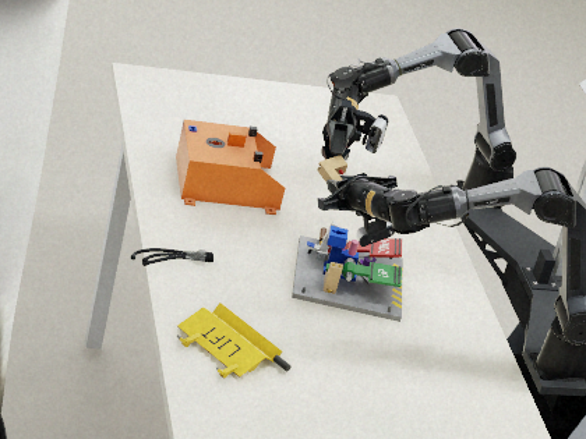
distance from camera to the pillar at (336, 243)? 3.01 m.
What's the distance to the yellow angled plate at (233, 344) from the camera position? 2.79 m.
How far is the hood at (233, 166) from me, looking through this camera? 3.16 m.
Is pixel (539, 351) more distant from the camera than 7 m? No.
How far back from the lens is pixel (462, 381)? 2.89 m.
